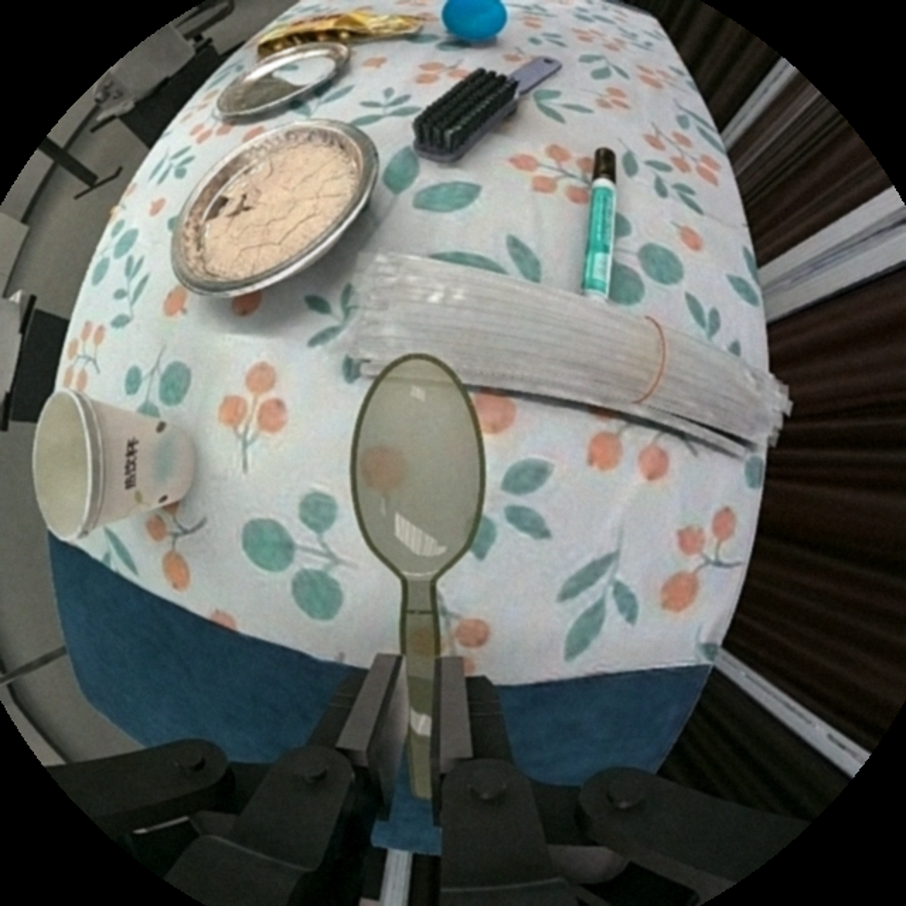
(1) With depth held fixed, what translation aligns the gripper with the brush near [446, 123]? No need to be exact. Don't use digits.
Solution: right: zero centimetres / up: twenty-six centimetres
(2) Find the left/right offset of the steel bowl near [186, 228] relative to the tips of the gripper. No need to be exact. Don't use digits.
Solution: left: fifteen centimetres
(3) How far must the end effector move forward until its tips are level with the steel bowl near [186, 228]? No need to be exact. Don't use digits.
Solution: seven centimetres
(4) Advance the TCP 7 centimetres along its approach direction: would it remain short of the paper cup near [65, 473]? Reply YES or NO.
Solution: NO
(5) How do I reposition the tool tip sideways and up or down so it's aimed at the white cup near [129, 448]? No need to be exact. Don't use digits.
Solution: left: fourteen centimetres / up: six centimetres
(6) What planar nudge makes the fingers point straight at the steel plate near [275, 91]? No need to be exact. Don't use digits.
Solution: left: sixteen centimetres / up: forty centimetres
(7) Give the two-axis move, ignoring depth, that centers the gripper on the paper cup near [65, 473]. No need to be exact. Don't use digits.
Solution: left: twenty-one centimetres / up: five centimetres
